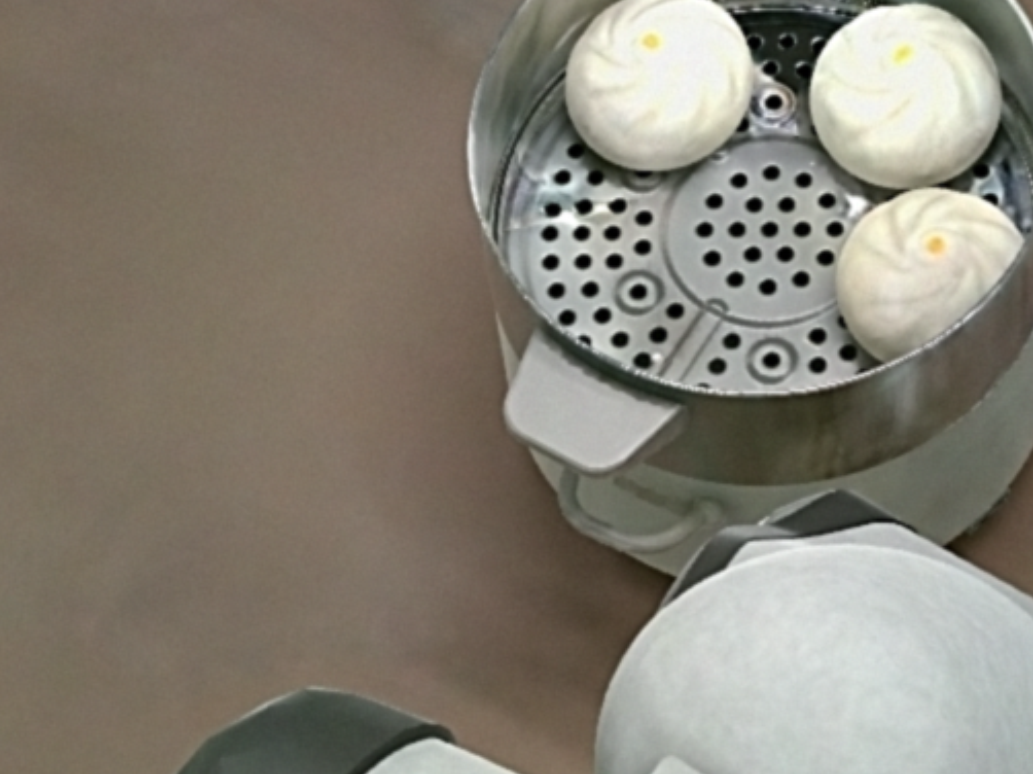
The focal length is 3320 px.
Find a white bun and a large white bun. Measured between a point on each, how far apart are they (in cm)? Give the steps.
White bun: at (935, 110), depth ≈ 136.8 cm
Large white bun: at (688, 66), depth ≈ 138.8 cm
Difference across the image ≈ 10.3 cm
Depth difference = 138.8 - 136.8 = 2.0 cm
Total distance = √(difference across the image² + depth difference²) = √(10.3² + 2.0²) = 10.5 cm
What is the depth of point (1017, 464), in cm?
144.1
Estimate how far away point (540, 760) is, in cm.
143.5
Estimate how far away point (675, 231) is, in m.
1.40
